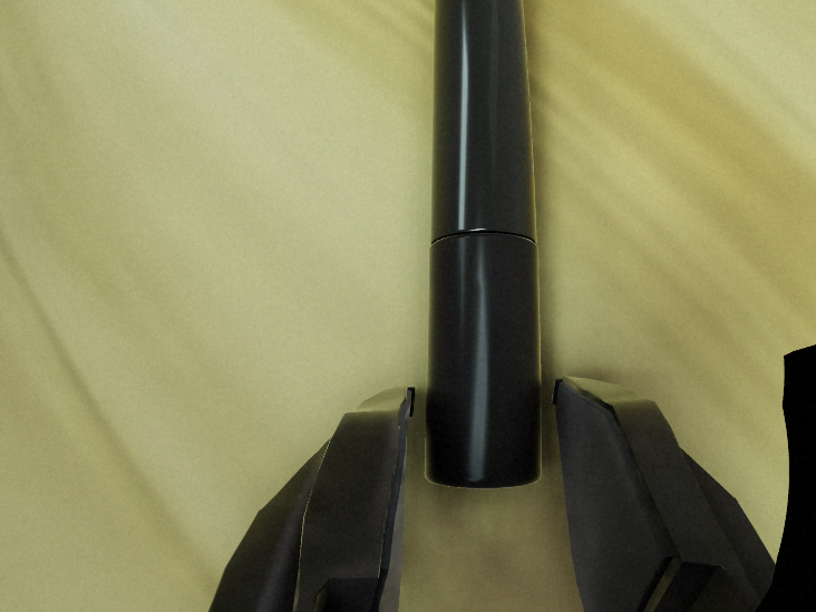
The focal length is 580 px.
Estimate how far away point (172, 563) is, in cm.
9.2
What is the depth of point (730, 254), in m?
0.113
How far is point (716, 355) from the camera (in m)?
0.106
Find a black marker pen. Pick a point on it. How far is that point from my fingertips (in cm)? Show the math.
Where the fingertips would meet: pixel (481, 392), depth ≈ 9.6 cm
Black marker pen: pixel (501, 137), depth ≈ 9.3 cm
Ahead = object depth - fingertip depth = 9.3 - 9.6 = -0.3 cm
Right of the fingertips ≈ 0.3 cm
Down from the fingertips ≈ -4.2 cm
Distance = √(ahead² + right² + down²) = √((-0.3)² + 0.3² + (-4.2)²) = 4.2 cm
